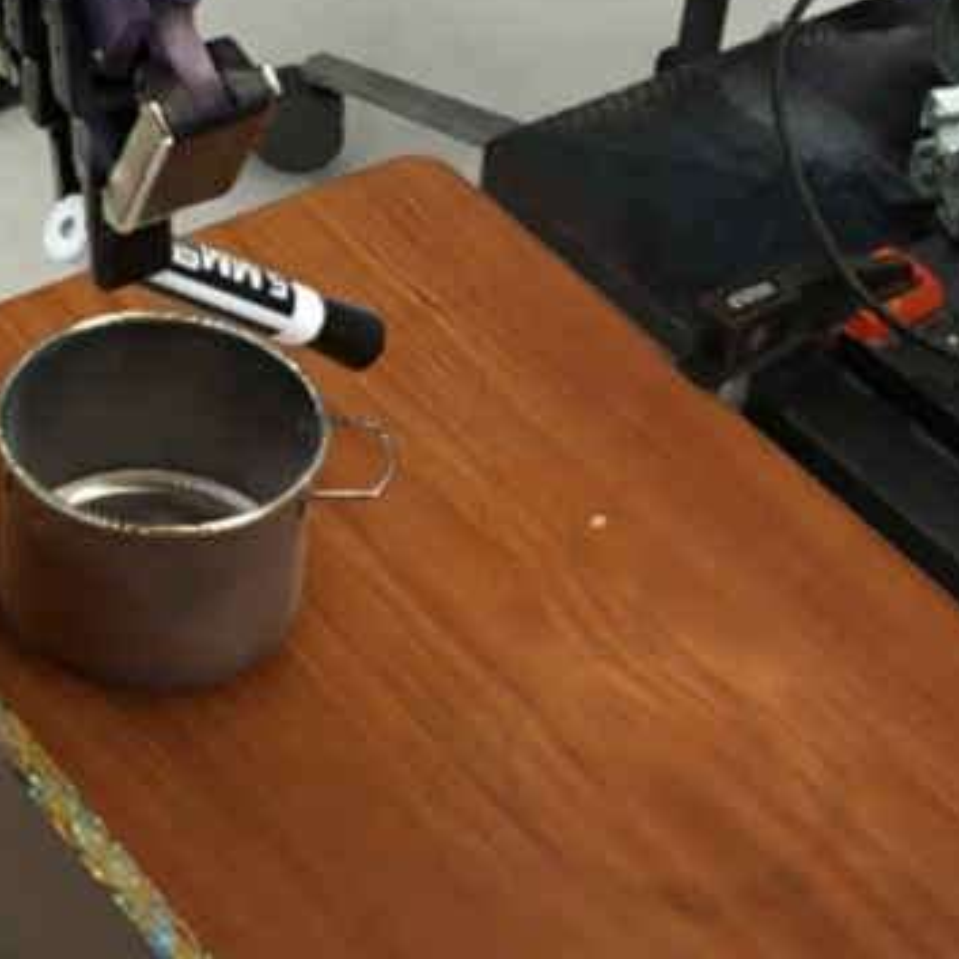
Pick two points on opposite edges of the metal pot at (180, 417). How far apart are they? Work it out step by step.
Physical size: about 11.2 cm
Opposite edges: (94, 317), (263, 656)
Apparent size = sqrt((263 - 94)^2 + (656 - 317)^2) = 379 px
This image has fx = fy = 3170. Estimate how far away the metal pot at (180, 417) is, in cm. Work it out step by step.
Depth = focal length * physical size / apparent size = 3170 * 11.2 / 379 = 93.7 cm
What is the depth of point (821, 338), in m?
1.10
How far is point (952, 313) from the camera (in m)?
1.11
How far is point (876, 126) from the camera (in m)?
1.22
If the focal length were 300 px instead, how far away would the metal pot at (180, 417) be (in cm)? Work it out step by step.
Depth = focal length * physical size / apparent size = 300 * 11.2 / 379 = 8.9 cm
